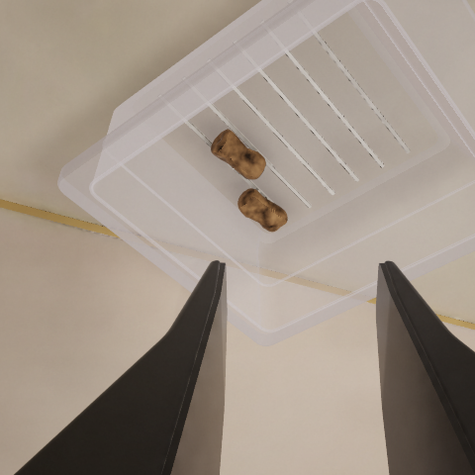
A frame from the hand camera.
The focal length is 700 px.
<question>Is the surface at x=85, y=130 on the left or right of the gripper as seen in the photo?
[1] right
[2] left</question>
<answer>[2]</answer>
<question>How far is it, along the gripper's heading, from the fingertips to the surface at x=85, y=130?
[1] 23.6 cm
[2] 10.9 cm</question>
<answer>[2]</answer>
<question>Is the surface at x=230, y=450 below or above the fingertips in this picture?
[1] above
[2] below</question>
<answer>[2]</answer>
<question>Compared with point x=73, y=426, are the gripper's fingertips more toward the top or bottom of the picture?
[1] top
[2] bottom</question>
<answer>[1]</answer>
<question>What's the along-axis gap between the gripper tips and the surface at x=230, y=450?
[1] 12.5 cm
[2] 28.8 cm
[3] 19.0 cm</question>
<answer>[3]</answer>
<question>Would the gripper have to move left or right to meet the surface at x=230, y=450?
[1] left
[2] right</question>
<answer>[1]</answer>
